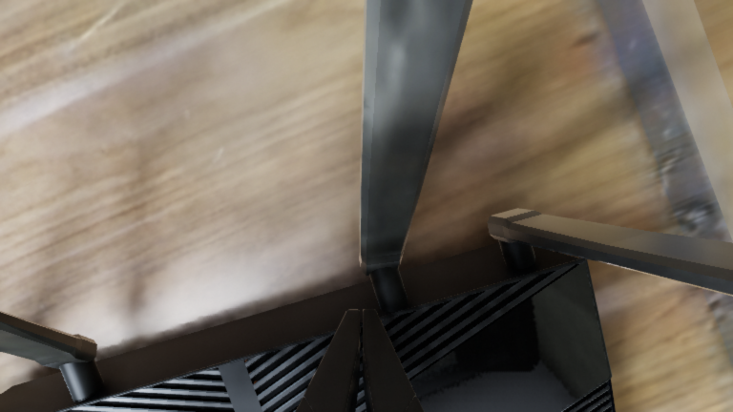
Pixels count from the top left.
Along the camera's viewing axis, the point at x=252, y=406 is 15 centimeters out.
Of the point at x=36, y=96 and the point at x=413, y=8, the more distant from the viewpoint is the point at x=36, y=96.
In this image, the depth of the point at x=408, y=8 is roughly 6 centimeters.
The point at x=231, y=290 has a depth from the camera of 18 centimeters.
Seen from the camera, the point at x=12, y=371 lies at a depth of 19 centimeters.
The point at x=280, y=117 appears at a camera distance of 18 centimeters.
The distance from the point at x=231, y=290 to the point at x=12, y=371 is 11 centimeters.
